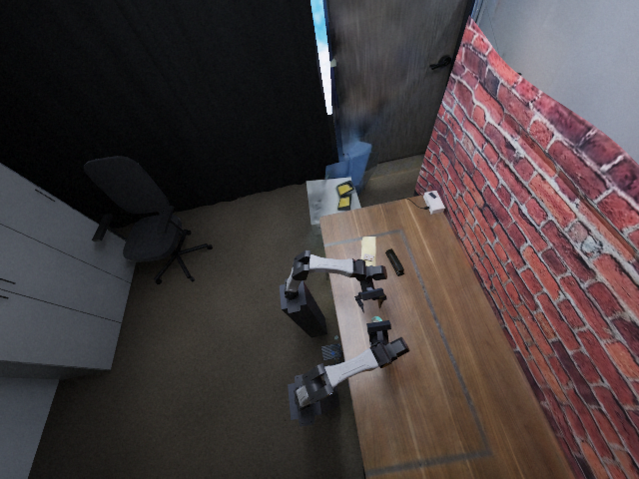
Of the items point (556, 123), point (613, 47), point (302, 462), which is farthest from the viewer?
point (302, 462)

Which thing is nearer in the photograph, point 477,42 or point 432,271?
point 477,42

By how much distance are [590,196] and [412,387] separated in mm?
939

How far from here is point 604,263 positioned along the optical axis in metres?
0.684

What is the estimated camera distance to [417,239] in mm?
1491

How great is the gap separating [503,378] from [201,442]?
2036mm

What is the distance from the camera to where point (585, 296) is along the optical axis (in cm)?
75.7

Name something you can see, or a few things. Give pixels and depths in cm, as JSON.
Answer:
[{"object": "yellow paper", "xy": [369, 247], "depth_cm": 151.4}, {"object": "white power strip box", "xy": [436, 209], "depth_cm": 152.0}]

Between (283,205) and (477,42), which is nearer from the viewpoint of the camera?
(477,42)

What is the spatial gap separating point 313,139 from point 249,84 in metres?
0.735

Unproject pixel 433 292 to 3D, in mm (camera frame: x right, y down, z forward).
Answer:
(580, 271, 1331)

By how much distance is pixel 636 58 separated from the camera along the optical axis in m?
1.087

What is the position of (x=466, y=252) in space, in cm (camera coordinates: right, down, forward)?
(78.0, 7.1, 139.1)

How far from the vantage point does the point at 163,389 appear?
2.142 metres

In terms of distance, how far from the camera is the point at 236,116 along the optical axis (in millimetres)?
2209

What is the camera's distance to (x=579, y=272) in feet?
2.494

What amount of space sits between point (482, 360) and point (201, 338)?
212.6cm

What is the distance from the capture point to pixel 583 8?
1.238 metres
